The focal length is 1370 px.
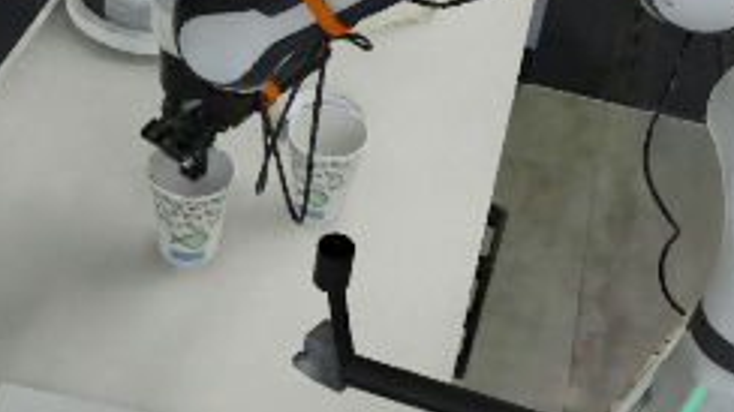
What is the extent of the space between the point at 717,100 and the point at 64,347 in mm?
670

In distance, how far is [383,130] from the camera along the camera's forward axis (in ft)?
5.46

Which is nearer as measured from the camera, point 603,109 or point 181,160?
point 181,160

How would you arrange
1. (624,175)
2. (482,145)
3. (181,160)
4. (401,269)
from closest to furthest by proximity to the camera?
(181,160) < (401,269) < (482,145) < (624,175)

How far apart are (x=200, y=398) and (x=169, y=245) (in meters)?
0.18

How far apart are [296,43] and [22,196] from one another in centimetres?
54.6

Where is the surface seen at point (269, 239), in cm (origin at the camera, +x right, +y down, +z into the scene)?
(-10.6, 3.6, 150.8)

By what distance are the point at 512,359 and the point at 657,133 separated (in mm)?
812

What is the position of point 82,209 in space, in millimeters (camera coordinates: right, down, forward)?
(-306, 3, 1506)

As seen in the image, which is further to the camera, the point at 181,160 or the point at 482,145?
the point at 482,145

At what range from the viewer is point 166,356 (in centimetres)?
137.4

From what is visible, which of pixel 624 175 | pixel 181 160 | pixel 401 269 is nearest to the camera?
pixel 181 160

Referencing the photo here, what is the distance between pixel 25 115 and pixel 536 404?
122.4 cm

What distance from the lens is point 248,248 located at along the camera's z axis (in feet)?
4.90

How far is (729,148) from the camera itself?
122.0 centimetres

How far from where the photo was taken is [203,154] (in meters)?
1.39

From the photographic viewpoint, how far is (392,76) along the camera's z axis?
1.74m

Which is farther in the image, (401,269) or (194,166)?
(401,269)

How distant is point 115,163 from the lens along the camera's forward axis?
156.4cm

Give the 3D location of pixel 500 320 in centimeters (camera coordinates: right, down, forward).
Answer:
(25.7, 22.0, 263.2)

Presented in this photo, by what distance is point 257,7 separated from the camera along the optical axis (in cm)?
107.0

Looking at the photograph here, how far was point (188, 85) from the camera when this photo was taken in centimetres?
128.4

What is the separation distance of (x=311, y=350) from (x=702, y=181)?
2249mm
